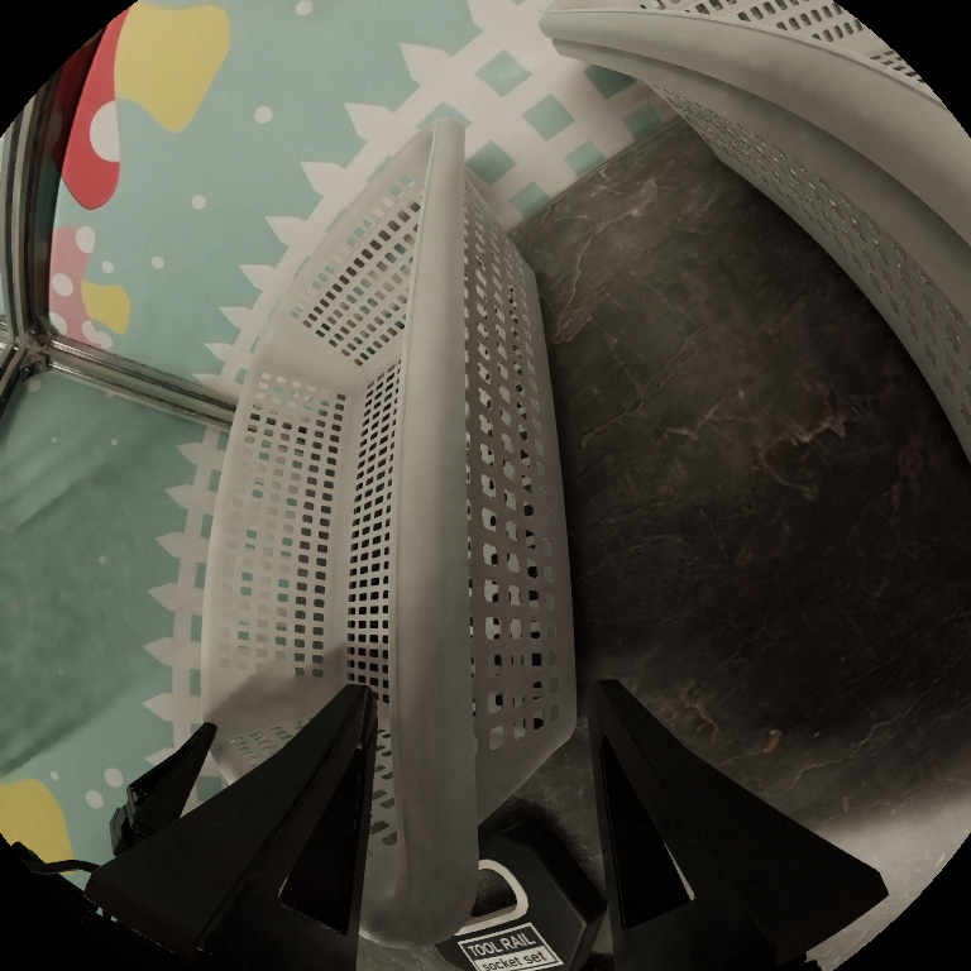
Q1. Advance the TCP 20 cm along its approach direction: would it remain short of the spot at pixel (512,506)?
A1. no

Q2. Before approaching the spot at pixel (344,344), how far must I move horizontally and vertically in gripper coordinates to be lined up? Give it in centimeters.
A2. left: 11.5 cm; up: 7.4 cm

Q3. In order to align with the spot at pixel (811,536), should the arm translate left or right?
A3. right

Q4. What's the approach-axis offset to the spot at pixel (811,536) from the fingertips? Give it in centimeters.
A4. 2.5 cm

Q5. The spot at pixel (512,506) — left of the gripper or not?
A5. no

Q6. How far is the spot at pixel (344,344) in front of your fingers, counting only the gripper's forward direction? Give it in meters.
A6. 0.282 m

